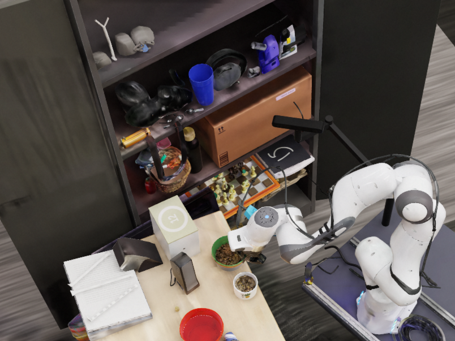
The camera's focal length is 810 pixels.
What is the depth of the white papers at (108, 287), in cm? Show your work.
Real span ≈ 21.8 cm
Edges: (75, 299), (136, 278)
Span in the image = √((136 - 75)² + (299 - 278)²) = 65 px
Distance = focal length × real span / span in the image = 810 × 21.8 / 65 = 271.7 cm
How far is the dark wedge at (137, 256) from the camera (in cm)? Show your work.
Real span ≈ 12.5 cm
Edges: (131, 238), (143, 271)
Span in the image = √((143 - 131)² + (271 - 238)²) = 35 px
Distance = focal length × real span / span in the image = 810 × 12.5 / 35 = 289.3 cm
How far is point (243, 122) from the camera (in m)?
3.175
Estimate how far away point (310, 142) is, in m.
3.585
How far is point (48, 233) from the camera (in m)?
3.103
